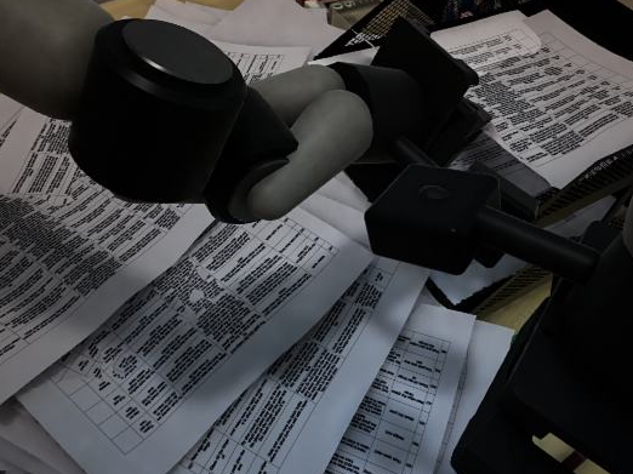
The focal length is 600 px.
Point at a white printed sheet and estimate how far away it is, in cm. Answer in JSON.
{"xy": [275, 261], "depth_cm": 52.5}
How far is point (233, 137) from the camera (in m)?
0.28
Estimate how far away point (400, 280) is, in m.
0.52
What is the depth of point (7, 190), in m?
0.56
